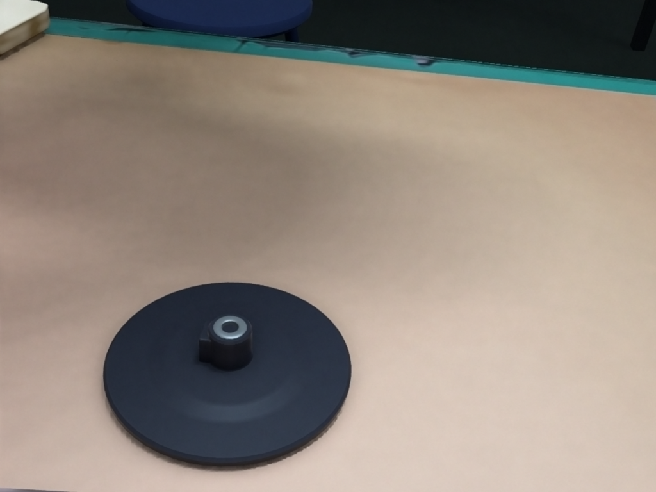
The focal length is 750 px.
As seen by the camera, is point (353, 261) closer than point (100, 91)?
Yes

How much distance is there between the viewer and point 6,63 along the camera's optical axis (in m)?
0.331

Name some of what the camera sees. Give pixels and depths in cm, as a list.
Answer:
- black disc (241, 362): 19.0 cm

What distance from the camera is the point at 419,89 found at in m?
0.345

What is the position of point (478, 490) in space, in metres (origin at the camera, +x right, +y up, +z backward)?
(0.035, -0.057, -0.173)

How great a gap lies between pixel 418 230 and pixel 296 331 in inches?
2.76

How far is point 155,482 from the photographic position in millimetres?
168

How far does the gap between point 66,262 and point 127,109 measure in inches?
3.98

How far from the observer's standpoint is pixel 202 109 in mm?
312

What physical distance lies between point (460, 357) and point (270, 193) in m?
0.095

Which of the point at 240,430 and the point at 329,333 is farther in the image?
the point at 329,333

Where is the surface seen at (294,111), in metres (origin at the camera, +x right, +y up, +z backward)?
(-0.014, 0.057, -0.317)

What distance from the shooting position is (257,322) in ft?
0.673

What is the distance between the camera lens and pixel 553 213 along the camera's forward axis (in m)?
0.270

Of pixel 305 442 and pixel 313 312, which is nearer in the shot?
pixel 305 442

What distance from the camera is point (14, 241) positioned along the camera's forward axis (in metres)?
0.232

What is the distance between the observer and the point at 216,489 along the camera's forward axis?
16.8cm
